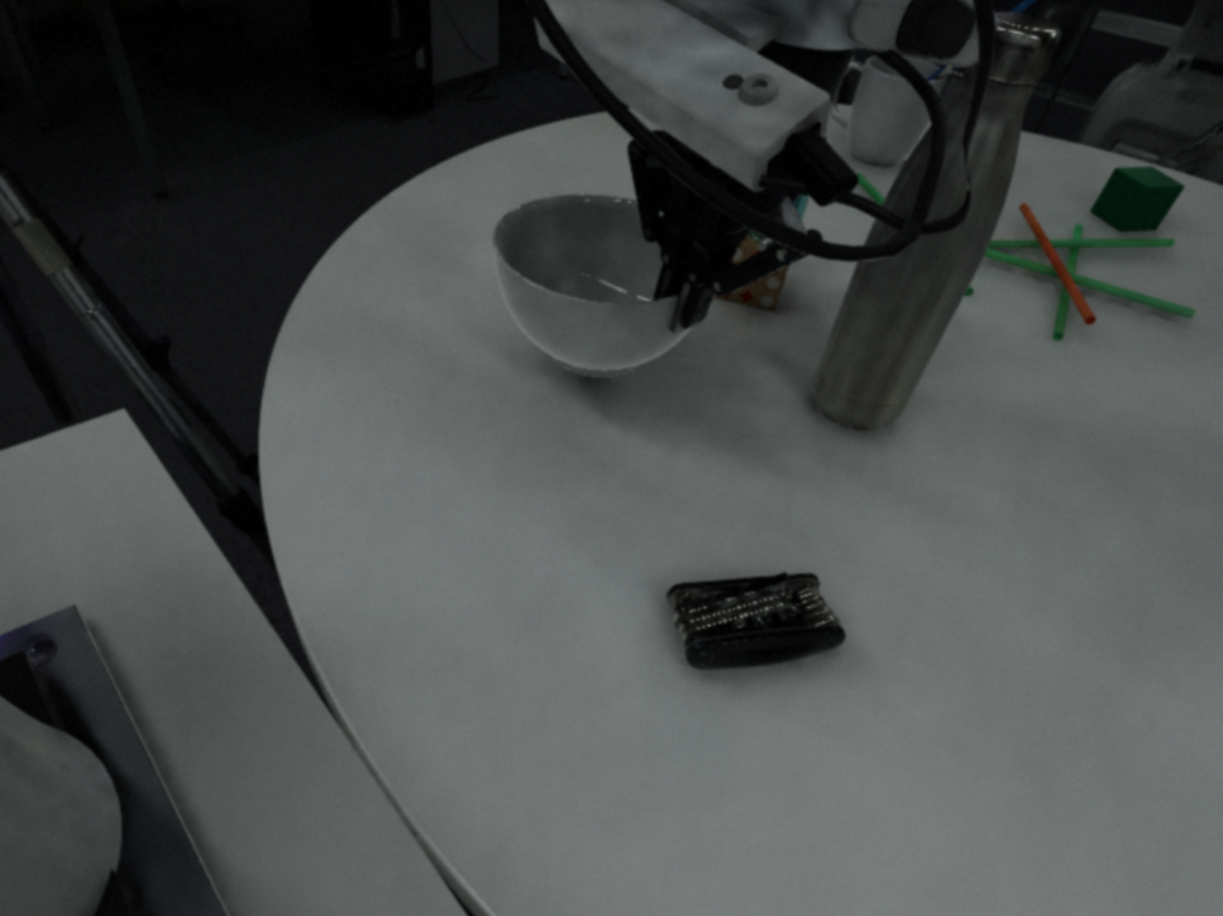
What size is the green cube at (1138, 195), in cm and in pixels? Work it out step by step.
Real span ≈ 7.8 cm
Edges: (1118, 231), (1155, 168)
Span in pixels = √((1155 − 1118)² + (231 − 168)²) = 73 px
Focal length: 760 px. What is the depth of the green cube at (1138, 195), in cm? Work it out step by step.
Depth = focal length × real span ÷ span in pixels = 760 × 7.8 ÷ 73 = 81.2 cm
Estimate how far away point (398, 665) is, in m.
0.397
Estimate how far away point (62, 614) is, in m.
0.391
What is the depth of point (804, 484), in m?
0.514
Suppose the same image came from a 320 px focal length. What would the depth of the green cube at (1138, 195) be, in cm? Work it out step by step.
Depth = focal length × real span ÷ span in pixels = 320 × 7.8 ÷ 73 = 34.2 cm
